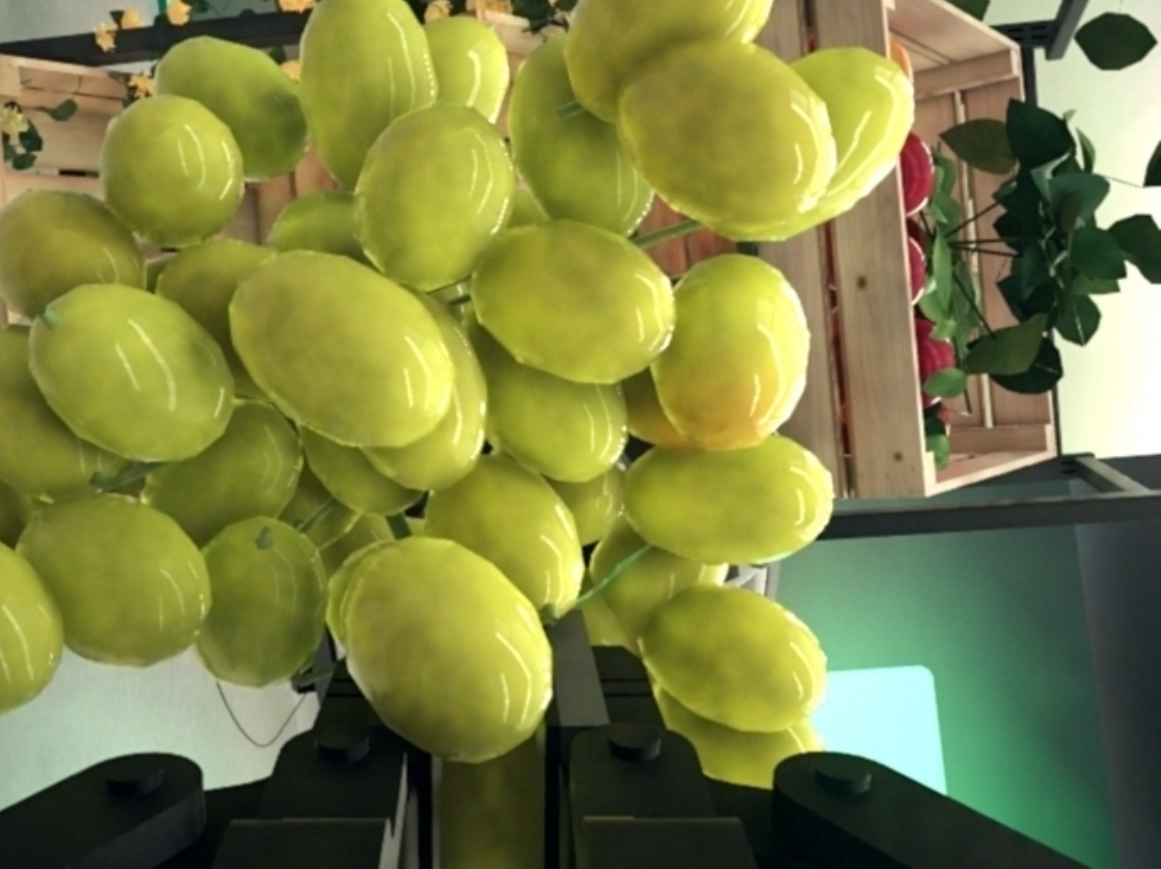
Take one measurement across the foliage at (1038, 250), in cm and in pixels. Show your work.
Actual size ≈ 25.8 cm
Endpoints: (1031, 393), (1046, 109)
Apparent size = √((1046 - 1031)² + (393 - 109)²) = 284 px
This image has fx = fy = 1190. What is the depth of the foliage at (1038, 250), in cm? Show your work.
Depth = focal length × actual size / apparent size = 1190 × 25.8 / 284 = 108.1 cm
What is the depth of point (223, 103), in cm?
17.1
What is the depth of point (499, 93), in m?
0.175
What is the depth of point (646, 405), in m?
0.156
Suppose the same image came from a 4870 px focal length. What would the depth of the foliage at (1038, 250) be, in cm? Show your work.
Depth = focal length × actual size / apparent size = 4870 × 25.8 / 284 = 442.4 cm
